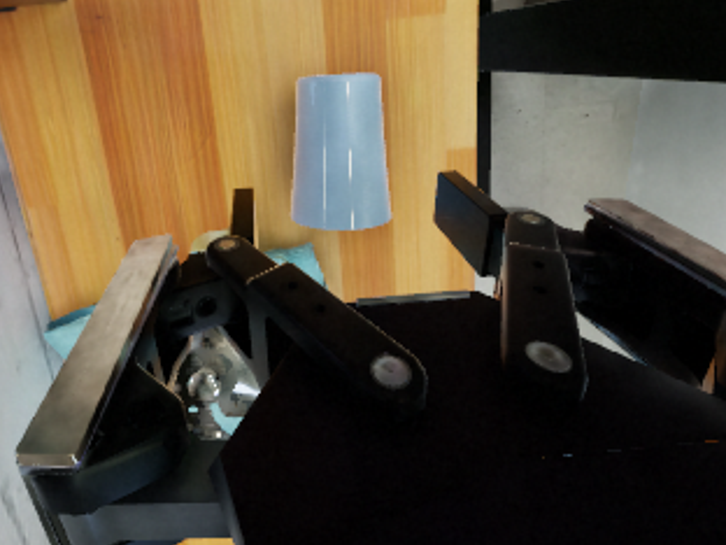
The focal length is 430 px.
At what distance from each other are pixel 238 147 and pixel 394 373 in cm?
17.0

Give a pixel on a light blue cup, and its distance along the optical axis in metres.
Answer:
[338,173], 0.183 metres

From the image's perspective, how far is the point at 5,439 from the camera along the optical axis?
0.198 metres

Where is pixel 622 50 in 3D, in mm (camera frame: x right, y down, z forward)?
(226, -221, 424)

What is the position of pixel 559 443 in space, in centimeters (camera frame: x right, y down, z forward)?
(2.5, 2.1, 7.9)

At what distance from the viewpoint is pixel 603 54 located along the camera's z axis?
17.51 inches

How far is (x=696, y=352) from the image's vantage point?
123mm

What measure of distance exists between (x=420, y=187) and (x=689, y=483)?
0.209m

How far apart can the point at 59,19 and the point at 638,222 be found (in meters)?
0.236

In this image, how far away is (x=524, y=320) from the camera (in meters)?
0.091

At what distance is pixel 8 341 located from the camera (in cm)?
19.3

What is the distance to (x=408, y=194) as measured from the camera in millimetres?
243

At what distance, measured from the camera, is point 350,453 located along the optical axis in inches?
2.86

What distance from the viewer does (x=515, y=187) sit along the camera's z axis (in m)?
0.907
